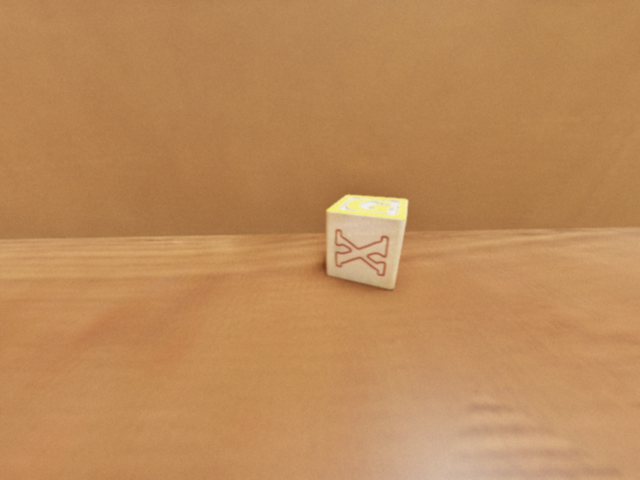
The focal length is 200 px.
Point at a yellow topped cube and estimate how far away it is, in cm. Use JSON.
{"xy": [380, 231], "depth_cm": 7.1}
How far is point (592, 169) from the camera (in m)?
0.12
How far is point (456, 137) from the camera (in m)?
0.12
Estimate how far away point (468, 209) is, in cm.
13.9
